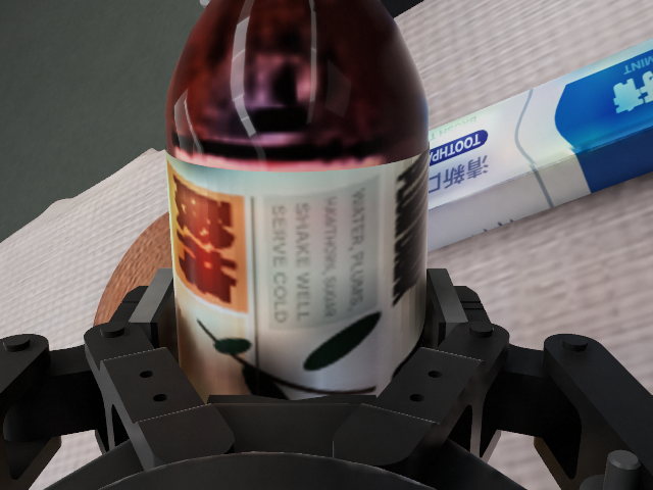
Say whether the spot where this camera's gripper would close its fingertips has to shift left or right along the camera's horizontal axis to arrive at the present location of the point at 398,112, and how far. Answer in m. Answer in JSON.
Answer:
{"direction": "right", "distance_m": 0.021}

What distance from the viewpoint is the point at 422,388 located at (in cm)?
13.0

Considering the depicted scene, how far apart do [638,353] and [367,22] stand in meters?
0.22

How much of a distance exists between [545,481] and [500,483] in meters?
0.23

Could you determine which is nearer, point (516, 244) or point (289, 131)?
point (289, 131)

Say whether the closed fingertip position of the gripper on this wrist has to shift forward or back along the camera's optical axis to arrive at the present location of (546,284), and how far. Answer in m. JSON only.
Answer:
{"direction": "forward", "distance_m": 0.156}

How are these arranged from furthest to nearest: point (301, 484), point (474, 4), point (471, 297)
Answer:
point (474, 4), point (471, 297), point (301, 484)

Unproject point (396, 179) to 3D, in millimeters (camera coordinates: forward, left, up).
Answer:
(162, -15, 14)

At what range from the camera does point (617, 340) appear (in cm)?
32.9

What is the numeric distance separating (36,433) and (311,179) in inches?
3.03

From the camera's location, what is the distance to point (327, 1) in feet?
0.51

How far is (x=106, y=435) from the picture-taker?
0.525 feet

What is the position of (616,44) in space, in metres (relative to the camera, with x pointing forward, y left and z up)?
(0.398, -0.152, 0.105)

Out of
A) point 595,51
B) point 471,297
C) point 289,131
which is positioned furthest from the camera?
point 595,51

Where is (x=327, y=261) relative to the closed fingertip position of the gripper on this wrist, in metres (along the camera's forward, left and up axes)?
(-0.047, -0.006, 0.012)

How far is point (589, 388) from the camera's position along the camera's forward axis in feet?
0.46

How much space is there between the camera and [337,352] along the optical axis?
16.6cm

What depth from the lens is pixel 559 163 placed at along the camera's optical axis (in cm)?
34.3

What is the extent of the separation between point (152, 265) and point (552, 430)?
0.44 m

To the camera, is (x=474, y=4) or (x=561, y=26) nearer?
(x=561, y=26)

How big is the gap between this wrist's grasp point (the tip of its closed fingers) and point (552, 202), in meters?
0.21

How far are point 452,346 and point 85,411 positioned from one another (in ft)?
0.25

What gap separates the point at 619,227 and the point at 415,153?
21.8cm

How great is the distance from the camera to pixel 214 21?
159 millimetres

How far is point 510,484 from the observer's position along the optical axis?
115 mm

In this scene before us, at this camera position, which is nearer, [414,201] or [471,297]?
[414,201]

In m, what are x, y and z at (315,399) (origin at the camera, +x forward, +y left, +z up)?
(0.140, 0.002, -0.028)
